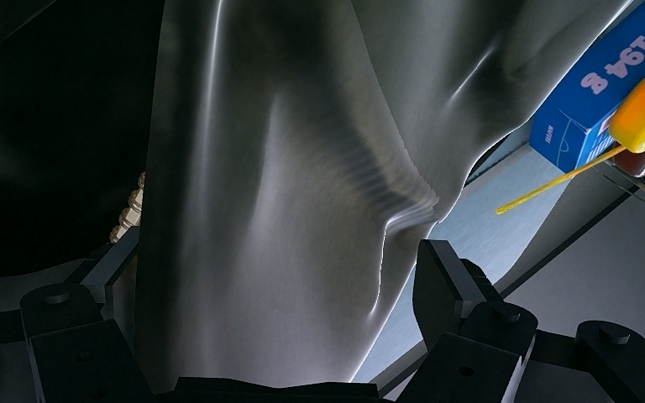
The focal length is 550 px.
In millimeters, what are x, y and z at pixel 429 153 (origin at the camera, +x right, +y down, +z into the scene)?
(58, -26, 298)

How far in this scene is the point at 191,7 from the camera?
112mm

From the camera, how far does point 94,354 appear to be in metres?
0.079

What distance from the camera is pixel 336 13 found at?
0.157m

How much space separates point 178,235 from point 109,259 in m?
0.017

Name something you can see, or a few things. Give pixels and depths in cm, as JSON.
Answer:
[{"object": "yellow tape measure", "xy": [633, 107], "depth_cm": 42.0}]

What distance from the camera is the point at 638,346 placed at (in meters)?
0.099

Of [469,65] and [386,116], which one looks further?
[469,65]

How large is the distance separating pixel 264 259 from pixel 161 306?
7.3cm

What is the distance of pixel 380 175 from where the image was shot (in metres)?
0.263

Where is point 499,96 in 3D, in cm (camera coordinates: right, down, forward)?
(9.9, -5.9, 31.1)

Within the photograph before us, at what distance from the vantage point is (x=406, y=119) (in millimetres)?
249

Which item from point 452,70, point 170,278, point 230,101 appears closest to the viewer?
point 170,278

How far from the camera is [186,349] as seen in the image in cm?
13.2

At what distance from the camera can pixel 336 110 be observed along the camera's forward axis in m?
0.196

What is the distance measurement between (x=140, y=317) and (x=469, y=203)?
467 millimetres

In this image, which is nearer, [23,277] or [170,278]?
[170,278]

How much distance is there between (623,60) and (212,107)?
1.366 feet
